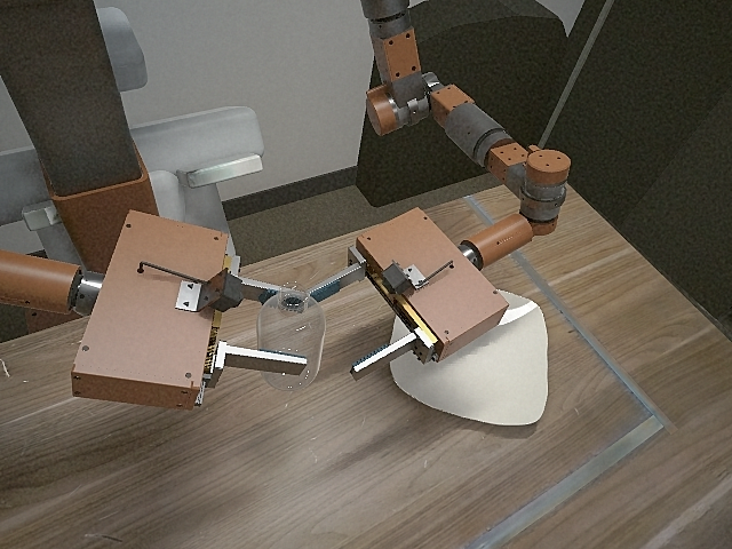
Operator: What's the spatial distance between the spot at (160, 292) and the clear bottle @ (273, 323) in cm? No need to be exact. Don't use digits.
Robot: nine centimetres
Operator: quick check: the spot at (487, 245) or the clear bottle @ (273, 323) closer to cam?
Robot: the clear bottle @ (273, 323)
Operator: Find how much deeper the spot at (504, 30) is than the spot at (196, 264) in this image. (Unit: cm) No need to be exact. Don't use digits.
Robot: one hundred twenty-six centimetres
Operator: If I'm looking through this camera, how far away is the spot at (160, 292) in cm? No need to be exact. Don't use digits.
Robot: forty centimetres
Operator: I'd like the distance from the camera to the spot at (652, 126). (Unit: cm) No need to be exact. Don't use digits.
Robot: one hundred ninety-two centimetres
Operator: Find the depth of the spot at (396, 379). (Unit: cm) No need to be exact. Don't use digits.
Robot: sixty-two centimetres
